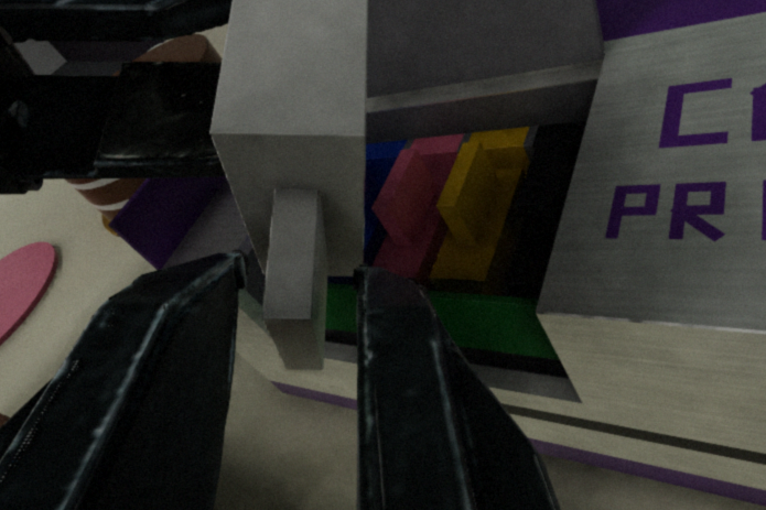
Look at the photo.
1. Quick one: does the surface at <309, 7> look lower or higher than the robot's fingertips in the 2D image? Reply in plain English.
The surface at <309, 7> is higher in the 2D image.
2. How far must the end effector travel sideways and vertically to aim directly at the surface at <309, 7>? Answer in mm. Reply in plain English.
The in-plane displacement between the gripper axis and the surface at <309, 7> amounts to 2 millimetres to the right and 37 millimetres up.
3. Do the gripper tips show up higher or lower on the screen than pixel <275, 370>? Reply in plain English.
The gripper tips are higher in the 2D image.
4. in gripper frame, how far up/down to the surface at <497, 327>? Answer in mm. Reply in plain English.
The up/down offset of the surface at <497, 327> from the tool axis, in the tool frame, is 46 millimetres down.
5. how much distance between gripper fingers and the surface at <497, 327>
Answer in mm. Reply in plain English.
The Euclidean distance from the gripper fingertips to the surface at <497, 327> is 76 millimetres.
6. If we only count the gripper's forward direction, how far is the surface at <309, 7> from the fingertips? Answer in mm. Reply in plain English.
Measured along the approach axis, the fingertips are short of the surface at <309, 7> by 7 millimetres.
